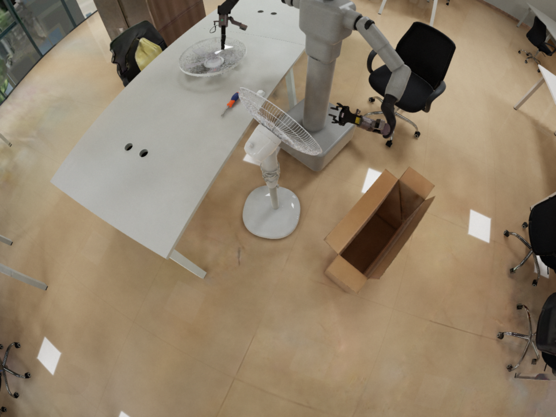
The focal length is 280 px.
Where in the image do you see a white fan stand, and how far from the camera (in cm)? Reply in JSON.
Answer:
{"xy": [266, 203], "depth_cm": 195.4}

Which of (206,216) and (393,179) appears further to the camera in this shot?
(206,216)

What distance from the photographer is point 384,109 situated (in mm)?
1179

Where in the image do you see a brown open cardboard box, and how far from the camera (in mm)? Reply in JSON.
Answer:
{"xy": [387, 216], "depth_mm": 1876}

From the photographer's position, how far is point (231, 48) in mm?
1650

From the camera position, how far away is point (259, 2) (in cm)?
202.8

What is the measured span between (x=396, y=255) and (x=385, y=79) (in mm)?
1412

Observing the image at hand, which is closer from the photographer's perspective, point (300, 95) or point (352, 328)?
point (352, 328)

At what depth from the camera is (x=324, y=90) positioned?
1607 millimetres

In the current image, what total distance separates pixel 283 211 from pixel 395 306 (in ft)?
3.343

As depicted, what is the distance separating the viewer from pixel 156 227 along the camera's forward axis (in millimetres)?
1149

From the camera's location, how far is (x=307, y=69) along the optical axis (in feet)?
5.016

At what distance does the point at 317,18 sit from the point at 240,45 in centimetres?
74.3

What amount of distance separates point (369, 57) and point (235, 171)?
138.8 cm

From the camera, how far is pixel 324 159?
194.8 centimetres

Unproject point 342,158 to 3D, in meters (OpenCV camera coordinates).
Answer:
(0.525, -0.402, 2.180)

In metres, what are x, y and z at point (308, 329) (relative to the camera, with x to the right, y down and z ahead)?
(0.192, 0.769, 1.645)

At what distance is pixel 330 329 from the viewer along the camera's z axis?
1639 millimetres

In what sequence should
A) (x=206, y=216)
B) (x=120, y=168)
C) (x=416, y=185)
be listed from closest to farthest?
(x=120, y=168), (x=416, y=185), (x=206, y=216)
